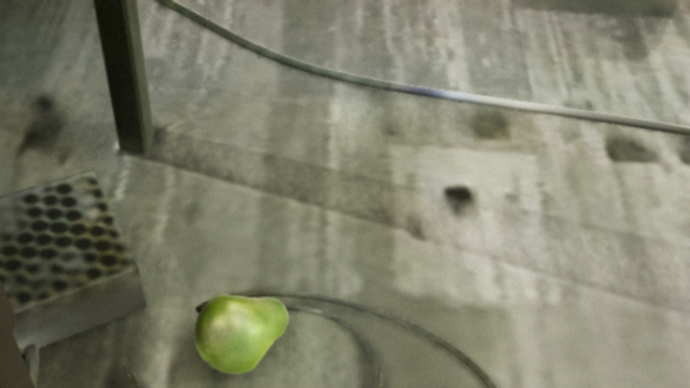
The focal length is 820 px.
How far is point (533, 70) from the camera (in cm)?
104.4
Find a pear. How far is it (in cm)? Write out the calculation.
Location: (238, 334)
Edges: (194, 331), (277, 337)
Span in pixels = √((277 − 194)² + (337 − 331)²) = 83 px
Actual span ≈ 7.3 cm
Depth = focal length × actual span ÷ span in pixels = 820 × 7.3 ÷ 83 = 72.1 cm
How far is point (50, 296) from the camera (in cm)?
69.6
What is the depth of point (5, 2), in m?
1.052
